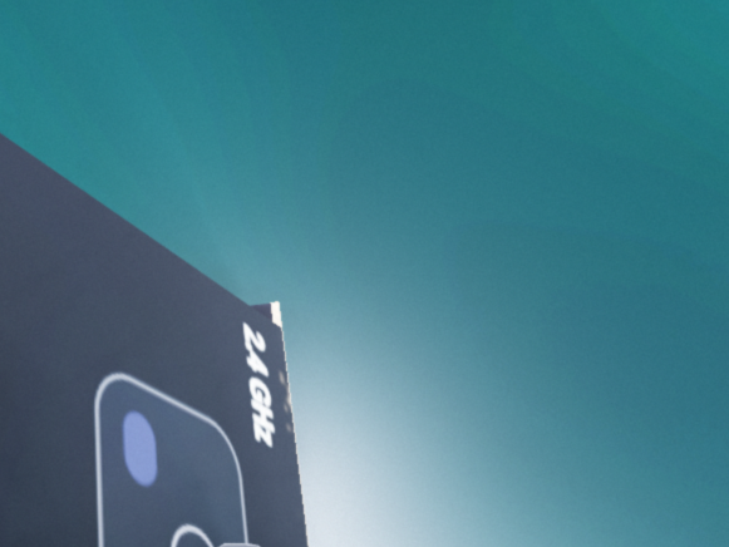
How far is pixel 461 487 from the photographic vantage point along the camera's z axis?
0.683 ft

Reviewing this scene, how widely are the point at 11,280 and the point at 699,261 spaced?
0.152m

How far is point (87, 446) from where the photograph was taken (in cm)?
12.7

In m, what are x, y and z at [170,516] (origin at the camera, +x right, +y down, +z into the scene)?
(-0.023, 0.029, 0.136)

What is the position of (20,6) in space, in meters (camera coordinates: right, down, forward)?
(-0.079, -0.062, 0.268)

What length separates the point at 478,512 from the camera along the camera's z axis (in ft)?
0.675

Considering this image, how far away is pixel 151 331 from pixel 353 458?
2.87 inches

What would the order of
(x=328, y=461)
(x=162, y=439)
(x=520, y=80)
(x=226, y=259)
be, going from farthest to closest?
(x=520, y=80), (x=226, y=259), (x=328, y=461), (x=162, y=439)

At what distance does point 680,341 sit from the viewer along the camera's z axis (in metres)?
0.225

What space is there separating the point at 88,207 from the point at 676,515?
12.1 centimetres

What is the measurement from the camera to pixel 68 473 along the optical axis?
12.2 centimetres

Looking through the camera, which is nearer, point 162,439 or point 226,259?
point 162,439

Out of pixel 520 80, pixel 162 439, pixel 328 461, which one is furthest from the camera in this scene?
pixel 520 80

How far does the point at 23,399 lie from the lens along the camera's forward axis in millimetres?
120

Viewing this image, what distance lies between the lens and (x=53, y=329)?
5.10 inches

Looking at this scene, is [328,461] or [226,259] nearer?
[328,461]

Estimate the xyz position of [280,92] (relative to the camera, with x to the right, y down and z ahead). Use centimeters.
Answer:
(-1.9, -4.0, 25.6)

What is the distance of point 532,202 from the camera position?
0.793ft

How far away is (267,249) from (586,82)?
0.083 meters

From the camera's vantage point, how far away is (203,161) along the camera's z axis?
0.805 ft

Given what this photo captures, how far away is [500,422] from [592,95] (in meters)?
0.083

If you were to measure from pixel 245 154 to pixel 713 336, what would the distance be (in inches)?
4.06
